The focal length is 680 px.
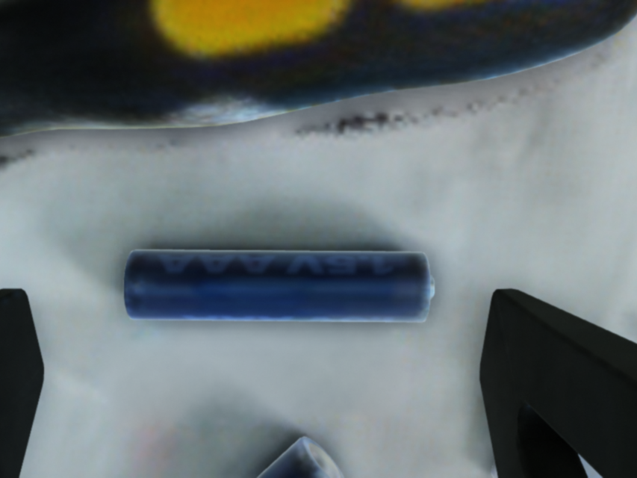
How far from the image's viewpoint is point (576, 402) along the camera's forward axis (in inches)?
2.40

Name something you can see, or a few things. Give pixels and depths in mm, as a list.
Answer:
- dark blue battery (356,294): 95 mm

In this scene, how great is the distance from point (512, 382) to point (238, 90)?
4.7 cm

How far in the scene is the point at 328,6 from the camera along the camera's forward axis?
0.077m

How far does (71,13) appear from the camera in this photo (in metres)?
0.080

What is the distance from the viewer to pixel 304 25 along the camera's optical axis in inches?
3.05

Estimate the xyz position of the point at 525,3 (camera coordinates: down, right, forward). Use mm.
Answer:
(-26, 23, 77)

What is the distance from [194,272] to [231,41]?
0.108 feet

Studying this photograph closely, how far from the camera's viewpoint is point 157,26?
78 millimetres

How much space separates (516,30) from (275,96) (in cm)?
2.9

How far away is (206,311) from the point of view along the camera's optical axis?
96mm

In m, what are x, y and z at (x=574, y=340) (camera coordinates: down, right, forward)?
(0.009, 0.023, 0.062)

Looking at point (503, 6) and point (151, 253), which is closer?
point (503, 6)

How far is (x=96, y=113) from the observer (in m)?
0.086

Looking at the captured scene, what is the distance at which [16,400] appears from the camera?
8.0 centimetres

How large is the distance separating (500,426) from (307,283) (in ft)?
0.102
